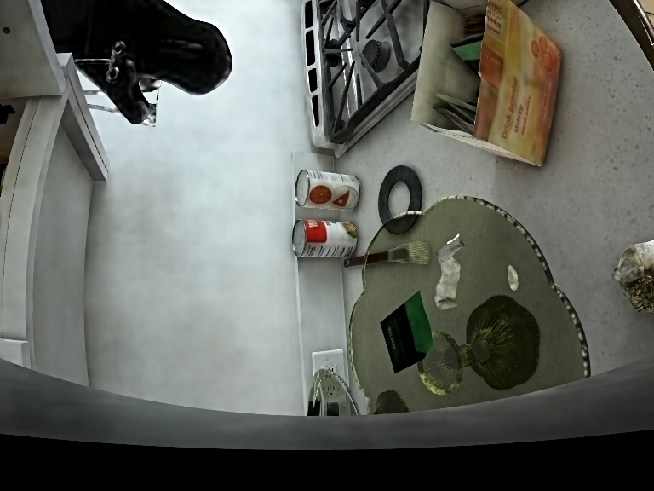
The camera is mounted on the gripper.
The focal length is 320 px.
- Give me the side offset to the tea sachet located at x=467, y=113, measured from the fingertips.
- 13.9 cm right
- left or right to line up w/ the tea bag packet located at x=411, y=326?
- Right
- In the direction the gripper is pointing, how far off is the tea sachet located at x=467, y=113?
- Roughly 9.5 cm
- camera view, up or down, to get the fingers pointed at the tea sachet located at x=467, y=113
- Up
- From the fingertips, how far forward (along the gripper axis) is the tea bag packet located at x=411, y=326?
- Roughly 12.7 cm
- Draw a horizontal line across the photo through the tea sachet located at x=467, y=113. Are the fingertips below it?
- Yes
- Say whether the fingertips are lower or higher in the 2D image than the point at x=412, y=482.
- Higher
